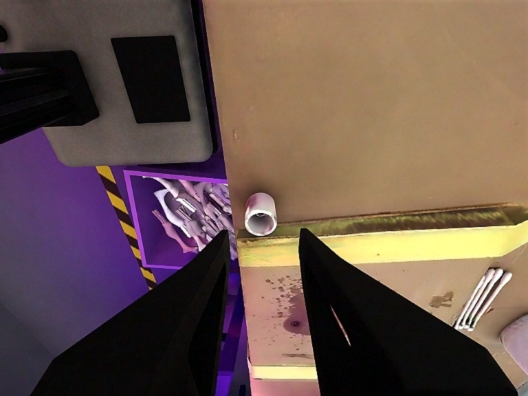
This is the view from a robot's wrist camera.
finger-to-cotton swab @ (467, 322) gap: 0.205 m
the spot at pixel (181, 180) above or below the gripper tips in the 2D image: Above
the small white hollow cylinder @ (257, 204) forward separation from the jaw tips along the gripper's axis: 0.016 m
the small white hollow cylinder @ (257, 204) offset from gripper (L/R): Left 0.003 m
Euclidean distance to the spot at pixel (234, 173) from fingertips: 0.038 m
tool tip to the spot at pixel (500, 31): 0.128 m
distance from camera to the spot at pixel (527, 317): 0.202 m
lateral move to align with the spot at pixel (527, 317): Right 0.213 m
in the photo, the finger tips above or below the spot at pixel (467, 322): Above
